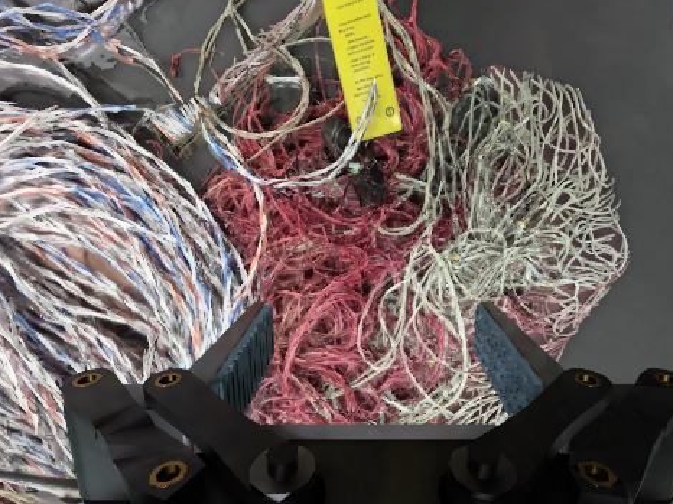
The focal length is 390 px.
- Measure the sideways offset of the cream wire hank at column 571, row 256 from the jaws. A rough figure will do.
- right by 6 in
- Exercise: find the lateral displacement from the fingertips to the tangled wire coil at column 57, row 0. A rough figure will do.
- left by 8 in
- Determine whether the yellow printed strip is within 2.8 in of the end-effector fingertips. Write 1 for yes and 0 for no.
- 0
